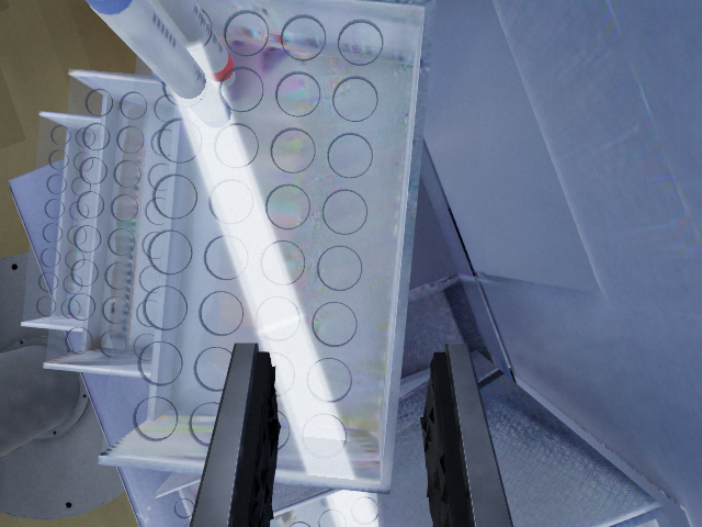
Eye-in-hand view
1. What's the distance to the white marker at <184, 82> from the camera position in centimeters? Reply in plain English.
Depth: 17.5 centimetres.
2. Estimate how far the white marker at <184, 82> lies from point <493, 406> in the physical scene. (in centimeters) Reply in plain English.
Roughly 23.6 centimetres.
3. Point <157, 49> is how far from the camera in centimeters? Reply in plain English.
Estimated at 15.0 centimetres.
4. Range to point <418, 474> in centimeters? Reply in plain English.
About 27.9 centimetres from the camera.
